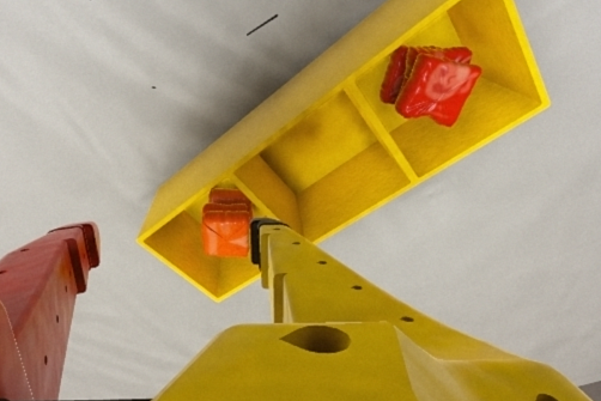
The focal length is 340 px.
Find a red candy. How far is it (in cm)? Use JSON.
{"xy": [441, 85], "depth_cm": 11.2}
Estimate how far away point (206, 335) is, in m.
0.236
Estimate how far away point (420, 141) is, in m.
0.134
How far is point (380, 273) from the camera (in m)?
0.204
